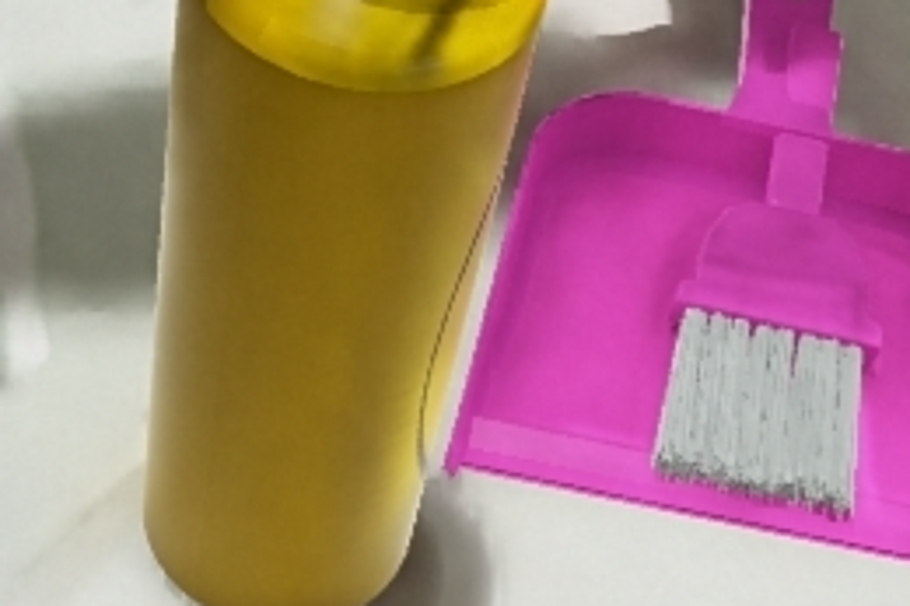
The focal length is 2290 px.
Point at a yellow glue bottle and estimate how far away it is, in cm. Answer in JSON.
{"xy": [386, 103], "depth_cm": 36.3}
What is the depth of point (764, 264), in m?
0.567
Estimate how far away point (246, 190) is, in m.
0.387
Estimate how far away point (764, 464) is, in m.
0.541
